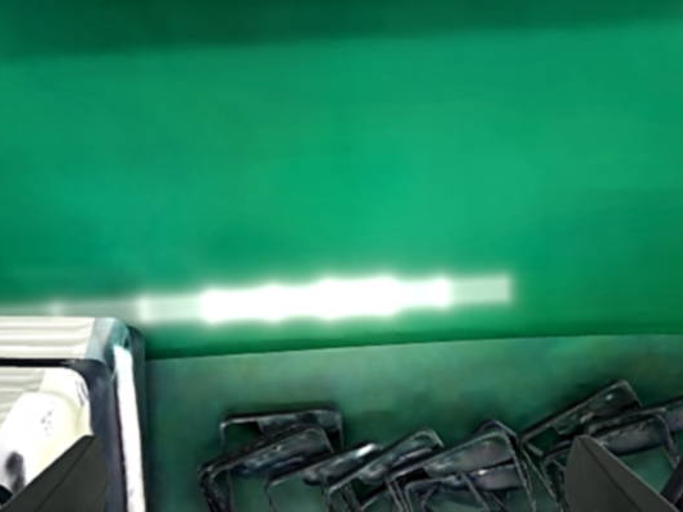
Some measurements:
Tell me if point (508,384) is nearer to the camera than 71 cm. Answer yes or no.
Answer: Yes.
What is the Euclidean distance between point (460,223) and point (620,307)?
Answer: 12 cm.
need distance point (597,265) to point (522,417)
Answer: 11 cm.
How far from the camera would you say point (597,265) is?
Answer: 41 cm.
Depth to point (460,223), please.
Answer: 41 cm.
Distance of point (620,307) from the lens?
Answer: 42 cm.
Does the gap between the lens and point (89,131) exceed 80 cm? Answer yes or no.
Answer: No.
